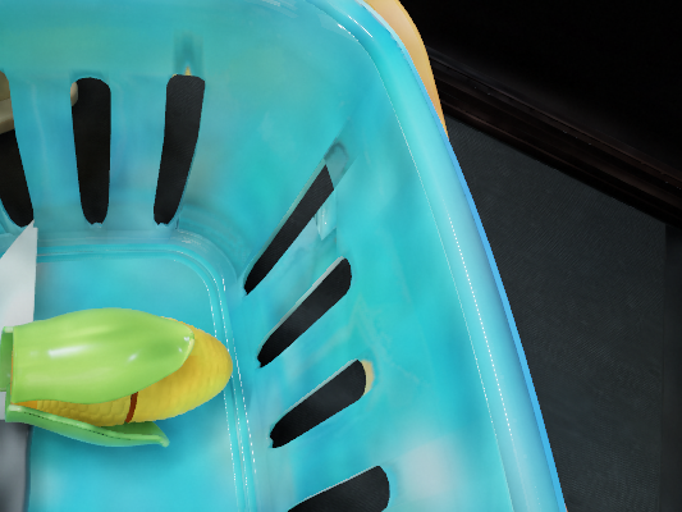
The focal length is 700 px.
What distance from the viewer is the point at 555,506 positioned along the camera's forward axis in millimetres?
148

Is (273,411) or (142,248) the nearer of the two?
(273,411)

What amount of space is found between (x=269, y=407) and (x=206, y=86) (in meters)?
0.119

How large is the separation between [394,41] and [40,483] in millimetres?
188

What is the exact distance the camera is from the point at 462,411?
0.542 ft

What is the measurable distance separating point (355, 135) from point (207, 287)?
0.112 meters

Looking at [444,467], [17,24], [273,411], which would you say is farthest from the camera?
[273,411]

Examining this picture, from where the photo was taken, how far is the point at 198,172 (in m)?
0.269

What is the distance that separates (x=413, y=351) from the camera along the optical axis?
18.5 cm

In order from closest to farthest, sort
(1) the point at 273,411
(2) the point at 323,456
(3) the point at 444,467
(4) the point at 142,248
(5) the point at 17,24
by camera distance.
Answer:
(3) the point at 444,467 < (5) the point at 17,24 < (2) the point at 323,456 < (1) the point at 273,411 < (4) the point at 142,248

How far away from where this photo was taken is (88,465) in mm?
245

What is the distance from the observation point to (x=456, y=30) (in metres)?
0.370

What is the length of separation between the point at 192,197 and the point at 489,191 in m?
0.162

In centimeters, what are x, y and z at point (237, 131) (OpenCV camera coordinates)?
(-3.7, -4.5, 25.1)

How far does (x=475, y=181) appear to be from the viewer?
0.366 meters

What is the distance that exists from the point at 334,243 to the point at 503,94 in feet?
0.641

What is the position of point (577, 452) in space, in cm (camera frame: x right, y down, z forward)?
(10.3, 8.5, 30.8)

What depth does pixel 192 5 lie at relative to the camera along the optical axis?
8.19 inches

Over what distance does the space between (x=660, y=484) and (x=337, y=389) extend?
0.495 ft

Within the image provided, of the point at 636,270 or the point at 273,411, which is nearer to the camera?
the point at 273,411

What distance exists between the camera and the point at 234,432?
266 mm

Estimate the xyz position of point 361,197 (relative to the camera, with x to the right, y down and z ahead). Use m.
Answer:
(0.006, -0.017, 0.209)

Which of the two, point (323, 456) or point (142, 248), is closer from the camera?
point (323, 456)
